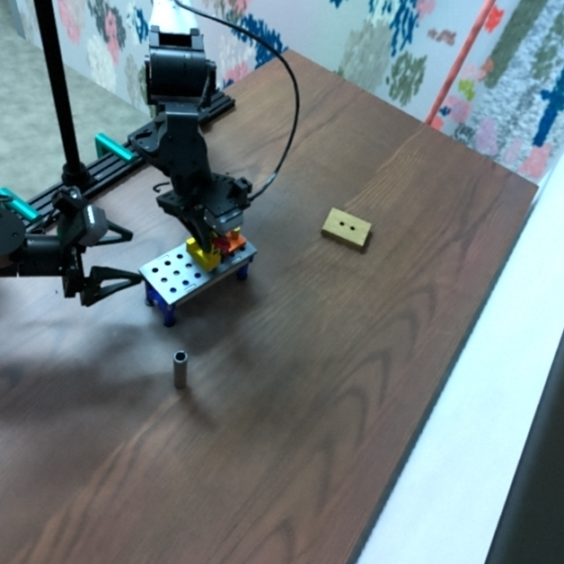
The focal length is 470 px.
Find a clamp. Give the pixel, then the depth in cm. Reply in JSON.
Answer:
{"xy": [198, 255], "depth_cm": 74.9}

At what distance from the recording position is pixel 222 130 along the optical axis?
1121 millimetres

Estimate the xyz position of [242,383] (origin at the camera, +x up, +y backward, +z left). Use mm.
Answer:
(-166, -769, 65)

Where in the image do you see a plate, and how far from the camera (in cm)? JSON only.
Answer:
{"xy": [164, 275], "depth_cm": 75.6}

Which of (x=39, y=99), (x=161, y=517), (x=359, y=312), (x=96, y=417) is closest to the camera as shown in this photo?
(x=161, y=517)

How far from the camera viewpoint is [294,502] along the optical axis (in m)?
0.68

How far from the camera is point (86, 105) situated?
2193 millimetres

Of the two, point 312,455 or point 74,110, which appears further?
point 74,110

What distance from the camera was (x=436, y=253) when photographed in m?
1.02

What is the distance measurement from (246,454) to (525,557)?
0.45m

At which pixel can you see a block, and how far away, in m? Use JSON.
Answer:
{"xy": [344, 225], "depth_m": 0.989}

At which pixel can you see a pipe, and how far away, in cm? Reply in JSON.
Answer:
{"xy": [179, 369], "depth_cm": 68.2}

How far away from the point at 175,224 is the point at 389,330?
0.46 meters

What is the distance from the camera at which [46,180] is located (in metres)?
1.90

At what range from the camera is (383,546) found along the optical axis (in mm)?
598

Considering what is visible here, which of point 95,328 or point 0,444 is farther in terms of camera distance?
point 95,328

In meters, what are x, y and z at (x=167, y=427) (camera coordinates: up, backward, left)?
(-0.219, -0.708, 0.172)

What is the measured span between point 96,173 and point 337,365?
24.10 inches

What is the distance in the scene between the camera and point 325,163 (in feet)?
3.68

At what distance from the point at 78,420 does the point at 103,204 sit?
0.43m

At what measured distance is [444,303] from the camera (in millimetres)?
942
